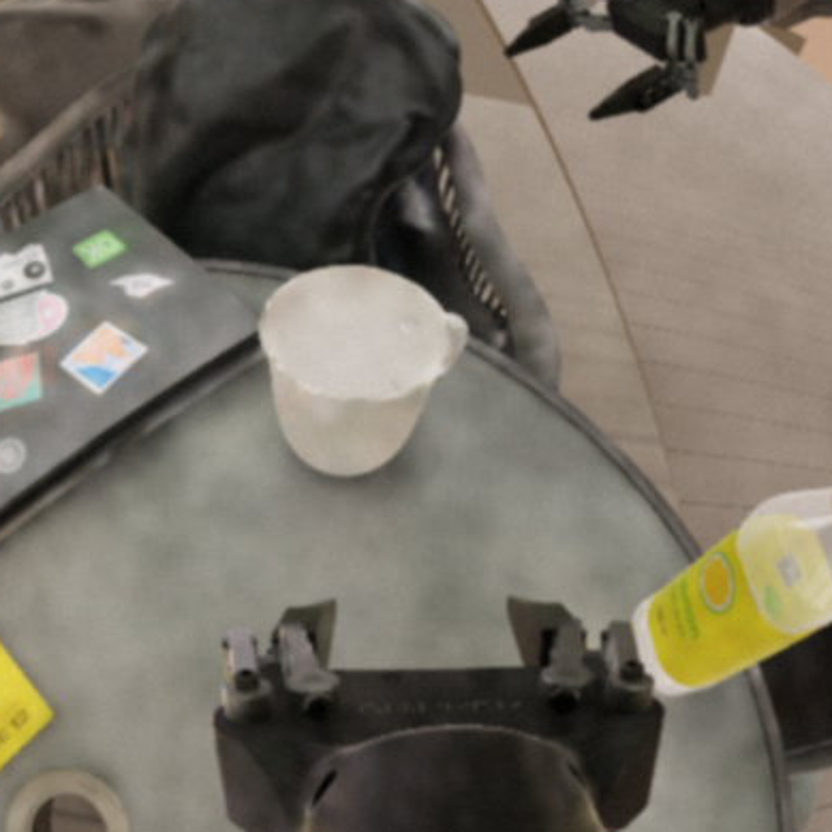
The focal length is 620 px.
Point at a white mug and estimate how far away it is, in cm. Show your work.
Position in the image: (360, 358)
Edge pixels: (290, 444), (397, 273)
Span in pixels = √((397 − 290)² + (444 − 273)²) = 202 px
Actual span ≈ 10.9 cm
Depth = focal length × actual span / span in pixels = 620 × 10.9 / 202 = 33.5 cm
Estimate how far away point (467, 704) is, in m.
0.120
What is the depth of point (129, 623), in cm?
30.3
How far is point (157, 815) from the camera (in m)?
0.254
